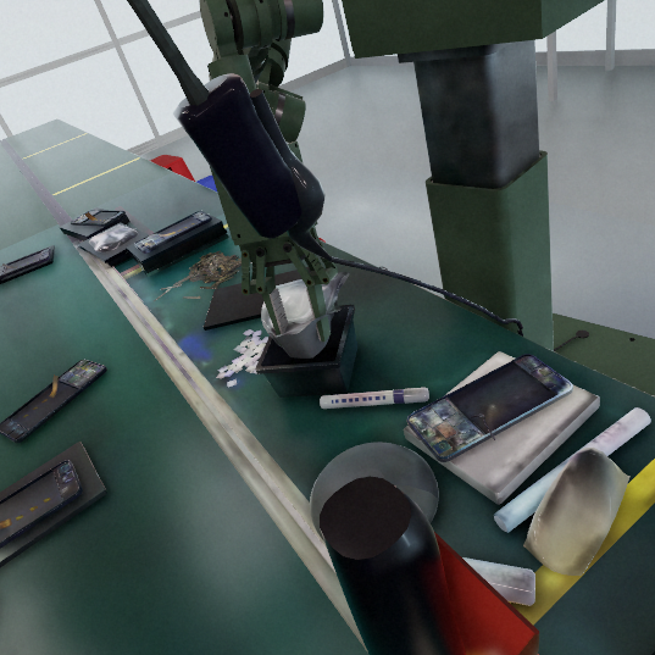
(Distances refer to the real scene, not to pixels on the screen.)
The distance of the spot at (398,408) from the spot at (390,259) is about 186.1 centimeters.
The distance of the thick white slab @ (501,460) from the red tapered wedge @ (500,645) is about 23.9 centimeters.
The distance of the spot at (426,295) from the opened black smartphone @ (61,493) is about 55.8 centimeters.
The distance of the beige curved shell @ (598,483) from the black curved cylinder @ (390,616) is about 27.1 centimeters.
The distance of the spot at (460,433) from the disassembled phone @ (533,383) is about 10.6 centimeters.
The distance of the spot at (627,364) from the spot at (100,540) is about 107.9 centimeters.
Measured from the camera, the beige curved shell @ (598,483) is 47.6 centimeters away.
From the viewpoint of this photo, the opened black smartphone @ (61,493) is 66.0 centimeters away.
